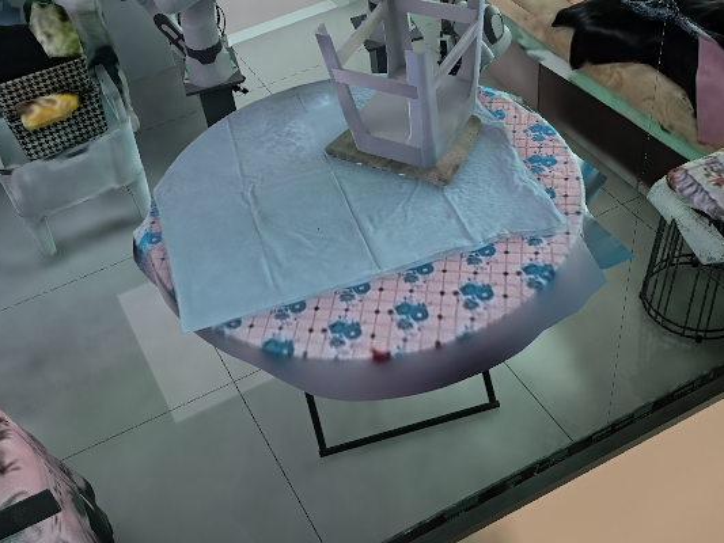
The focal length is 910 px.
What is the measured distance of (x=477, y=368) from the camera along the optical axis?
2226 millimetres

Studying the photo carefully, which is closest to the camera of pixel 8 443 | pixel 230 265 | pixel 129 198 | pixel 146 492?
pixel 8 443

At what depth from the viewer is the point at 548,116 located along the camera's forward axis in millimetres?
3892

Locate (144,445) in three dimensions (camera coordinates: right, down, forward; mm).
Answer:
(-693, 556, 2899)

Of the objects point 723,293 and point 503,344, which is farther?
point 723,293

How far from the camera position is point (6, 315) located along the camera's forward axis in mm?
3391

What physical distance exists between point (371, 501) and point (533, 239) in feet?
3.027

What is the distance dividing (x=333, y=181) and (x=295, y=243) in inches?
10.51

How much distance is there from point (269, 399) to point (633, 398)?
1148 millimetres

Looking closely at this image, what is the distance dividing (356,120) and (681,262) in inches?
54.54

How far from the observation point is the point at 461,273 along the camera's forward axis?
2273 mm

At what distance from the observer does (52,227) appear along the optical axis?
3737 millimetres

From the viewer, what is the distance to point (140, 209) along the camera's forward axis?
3.678 metres

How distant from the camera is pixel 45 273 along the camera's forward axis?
353.7 centimetres

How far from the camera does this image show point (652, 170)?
11.114 ft

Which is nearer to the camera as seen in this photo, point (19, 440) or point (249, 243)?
point (19, 440)

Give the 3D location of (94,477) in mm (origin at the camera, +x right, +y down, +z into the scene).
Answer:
(-834, 642, 2833)
